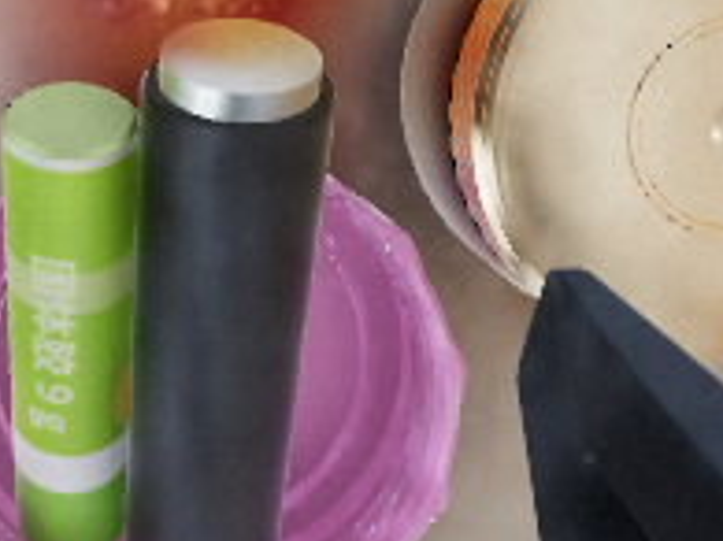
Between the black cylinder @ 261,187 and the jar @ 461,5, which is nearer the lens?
The black cylinder is nearer.
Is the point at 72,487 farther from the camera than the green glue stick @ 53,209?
Yes.
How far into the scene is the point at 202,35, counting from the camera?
Maybe 129 millimetres.
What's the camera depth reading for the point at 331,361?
Around 179 millimetres.
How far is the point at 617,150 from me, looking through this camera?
The depth is 136 millimetres.
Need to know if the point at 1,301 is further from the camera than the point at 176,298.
Yes.
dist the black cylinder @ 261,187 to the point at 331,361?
57 millimetres
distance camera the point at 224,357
Roughly 138 millimetres.
